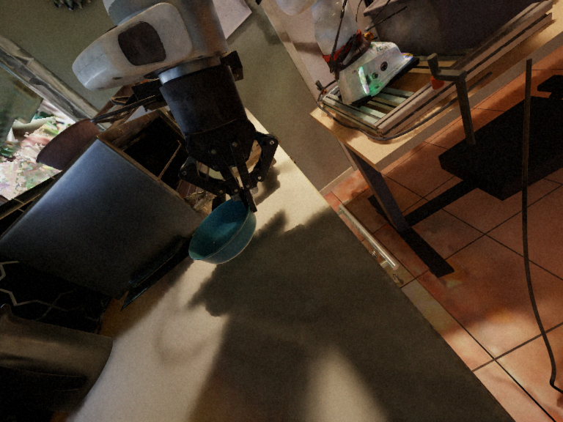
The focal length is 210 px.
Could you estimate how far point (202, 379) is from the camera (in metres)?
0.24

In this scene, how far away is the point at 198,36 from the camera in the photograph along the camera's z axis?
0.18 metres

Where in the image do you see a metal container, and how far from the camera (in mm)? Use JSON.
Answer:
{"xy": [37, 356], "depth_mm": 338}

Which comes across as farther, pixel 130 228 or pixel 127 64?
pixel 130 228

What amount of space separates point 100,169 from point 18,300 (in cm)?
39.4

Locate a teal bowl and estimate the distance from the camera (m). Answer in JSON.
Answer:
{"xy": [233, 220], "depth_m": 0.368}

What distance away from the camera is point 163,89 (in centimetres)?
20.1

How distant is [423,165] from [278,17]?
124.8 centimetres

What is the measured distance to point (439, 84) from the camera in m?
0.48

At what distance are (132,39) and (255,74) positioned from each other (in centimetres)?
134.3

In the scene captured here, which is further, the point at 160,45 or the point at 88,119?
the point at 88,119

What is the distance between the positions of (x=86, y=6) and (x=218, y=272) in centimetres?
147.1

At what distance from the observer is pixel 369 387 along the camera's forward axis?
0.499 feet

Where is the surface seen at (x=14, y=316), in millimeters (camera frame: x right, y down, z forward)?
(-444, 176, 354)

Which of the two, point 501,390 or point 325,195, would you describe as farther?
point 325,195

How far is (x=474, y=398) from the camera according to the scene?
4.77 inches

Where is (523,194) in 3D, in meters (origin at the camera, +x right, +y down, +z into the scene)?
(0.557, -0.038, 0.491)

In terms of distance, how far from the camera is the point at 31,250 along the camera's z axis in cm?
39.0

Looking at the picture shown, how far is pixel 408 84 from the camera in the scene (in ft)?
2.13
